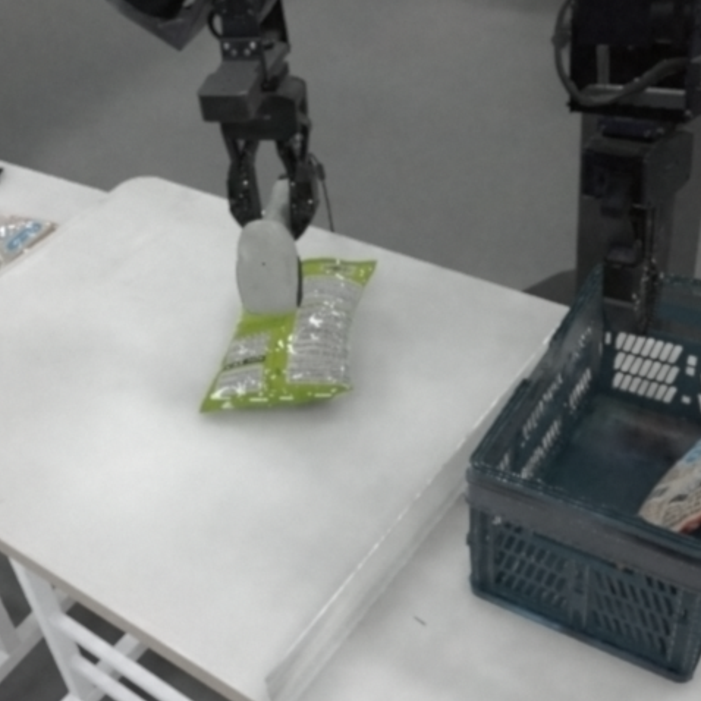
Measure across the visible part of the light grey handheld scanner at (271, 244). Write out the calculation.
Real size ~ 6.1 cm
Opposite edges: (236, 249), (294, 242)
Apparent size = sqrt((294 - 236)**2 + (249 - 242)**2) = 58 px
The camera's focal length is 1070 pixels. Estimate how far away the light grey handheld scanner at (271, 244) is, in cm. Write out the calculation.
Depth = focal length * real size / apparent size = 1070 * 6.1 / 58 = 112.5 cm
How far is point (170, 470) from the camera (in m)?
1.123
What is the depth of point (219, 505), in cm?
107.6
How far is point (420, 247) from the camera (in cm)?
268.3
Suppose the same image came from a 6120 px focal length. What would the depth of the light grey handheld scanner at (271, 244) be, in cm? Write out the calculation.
Depth = focal length * real size / apparent size = 6120 * 6.1 / 58 = 643.7 cm
